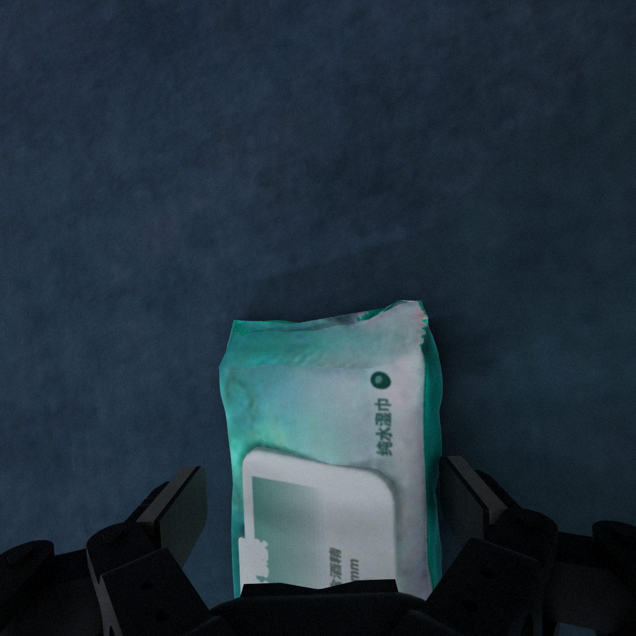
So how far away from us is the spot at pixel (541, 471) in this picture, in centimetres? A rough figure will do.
I'd say 16 centimetres.

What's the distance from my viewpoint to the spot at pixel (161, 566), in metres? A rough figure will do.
Roughly 0.07 metres from the viewpoint.

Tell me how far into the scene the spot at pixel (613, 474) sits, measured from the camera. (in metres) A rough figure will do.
Looks like 0.15 metres.

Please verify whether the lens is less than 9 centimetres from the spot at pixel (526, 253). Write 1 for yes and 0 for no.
0

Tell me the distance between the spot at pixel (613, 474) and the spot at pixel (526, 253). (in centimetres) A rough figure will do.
Approximately 10 centimetres.

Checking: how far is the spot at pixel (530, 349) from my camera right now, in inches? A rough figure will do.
It's 6 inches away.

